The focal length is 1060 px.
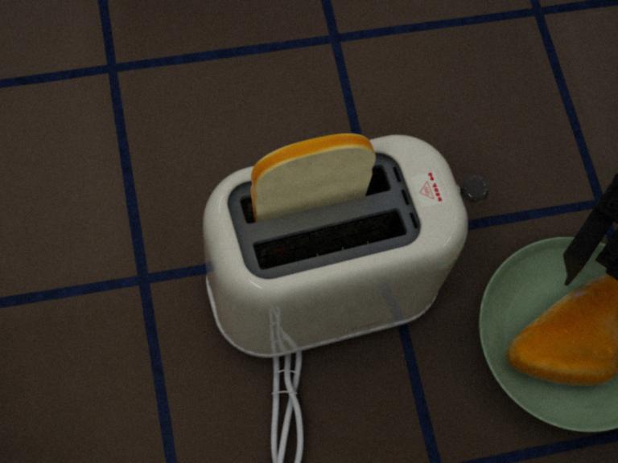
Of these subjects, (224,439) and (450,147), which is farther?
(450,147)

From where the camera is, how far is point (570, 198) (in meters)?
1.111

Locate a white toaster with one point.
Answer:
[409,261]

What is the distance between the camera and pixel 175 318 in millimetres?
1028

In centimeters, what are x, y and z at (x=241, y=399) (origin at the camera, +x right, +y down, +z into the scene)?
(-6.4, 15.9, 100.5)

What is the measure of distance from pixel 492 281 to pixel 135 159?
0.381 meters

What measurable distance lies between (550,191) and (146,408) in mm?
471

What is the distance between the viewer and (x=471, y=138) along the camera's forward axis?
3.696 feet

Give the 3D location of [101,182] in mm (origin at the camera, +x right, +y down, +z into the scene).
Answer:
(-210, -49, 1073)

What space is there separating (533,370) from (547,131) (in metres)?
0.276

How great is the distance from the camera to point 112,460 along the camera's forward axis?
974 mm

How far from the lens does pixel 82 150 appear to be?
108.4 centimetres

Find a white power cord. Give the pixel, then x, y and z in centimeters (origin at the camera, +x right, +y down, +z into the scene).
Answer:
(273, 438), at (-3.3, 19.3, 98.8)

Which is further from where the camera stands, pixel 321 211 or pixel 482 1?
pixel 482 1

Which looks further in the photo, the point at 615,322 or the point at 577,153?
the point at 577,153

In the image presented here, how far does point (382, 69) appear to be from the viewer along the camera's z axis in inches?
45.21

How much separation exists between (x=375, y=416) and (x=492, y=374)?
0.125 metres

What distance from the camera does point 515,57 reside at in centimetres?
116.8

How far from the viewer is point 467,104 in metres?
1.141
